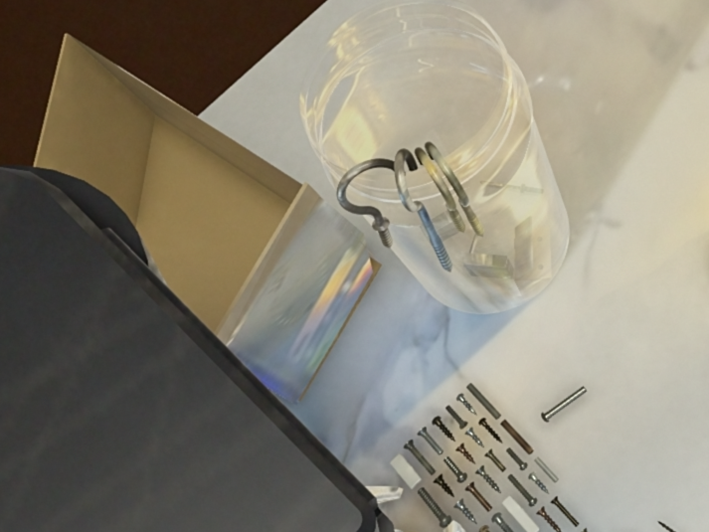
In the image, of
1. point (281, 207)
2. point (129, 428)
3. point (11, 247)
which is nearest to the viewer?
point (129, 428)

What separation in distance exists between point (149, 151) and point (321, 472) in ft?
1.86

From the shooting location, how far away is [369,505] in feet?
0.67

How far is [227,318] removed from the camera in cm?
44.4

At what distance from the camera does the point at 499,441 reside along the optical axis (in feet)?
1.78

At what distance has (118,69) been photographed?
2.061 feet

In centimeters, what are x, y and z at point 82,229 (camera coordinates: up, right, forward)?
(1.0, -7.2, 24.3)

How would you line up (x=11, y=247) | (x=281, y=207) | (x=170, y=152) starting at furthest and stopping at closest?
(x=170, y=152), (x=281, y=207), (x=11, y=247)

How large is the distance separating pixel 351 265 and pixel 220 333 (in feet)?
0.50

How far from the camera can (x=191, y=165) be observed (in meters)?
0.71

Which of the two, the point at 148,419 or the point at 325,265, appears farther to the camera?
the point at 325,265

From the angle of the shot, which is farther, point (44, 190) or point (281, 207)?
point (281, 207)

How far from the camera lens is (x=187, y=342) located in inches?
8.82

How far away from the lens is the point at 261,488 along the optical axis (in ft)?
0.67

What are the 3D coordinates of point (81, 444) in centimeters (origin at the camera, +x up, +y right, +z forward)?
(-4.1, -6.3, 21.4)

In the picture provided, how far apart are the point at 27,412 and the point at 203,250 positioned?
1.513ft

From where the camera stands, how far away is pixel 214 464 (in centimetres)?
20.9

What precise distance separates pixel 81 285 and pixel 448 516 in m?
0.36

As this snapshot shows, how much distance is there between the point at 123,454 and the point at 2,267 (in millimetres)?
64

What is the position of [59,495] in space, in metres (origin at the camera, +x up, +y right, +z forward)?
(-0.052, -0.066, 0.208)

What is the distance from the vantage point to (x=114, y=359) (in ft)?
0.73

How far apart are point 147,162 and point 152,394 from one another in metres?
0.54
